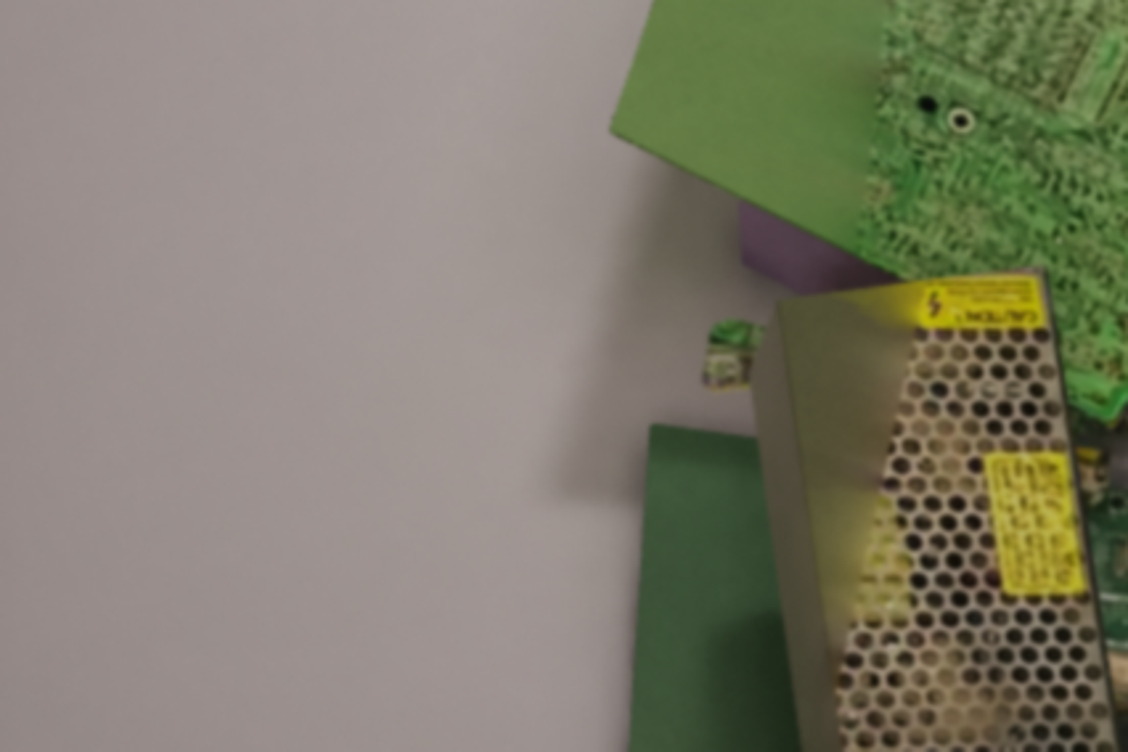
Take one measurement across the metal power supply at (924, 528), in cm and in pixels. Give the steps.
Actual size ≈ 8.3 cm
Edges: (773, 550), (1085, 505)
Size in pixels = √((1085 - 773)² + (550 - 505)²) = 315 px
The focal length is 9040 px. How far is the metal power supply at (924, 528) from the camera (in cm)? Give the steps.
Depth = focal length × actual size / size in pixels = 9040 × 8.3 / 315 = 238.2 cm
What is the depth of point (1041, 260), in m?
2.432
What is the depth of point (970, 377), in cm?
235.3
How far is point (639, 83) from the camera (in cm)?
242.4
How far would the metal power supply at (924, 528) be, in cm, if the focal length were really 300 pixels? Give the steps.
Depth = focal length × actual size / size in pixels = 300 × 8.3 / 315 = 7.9 cm
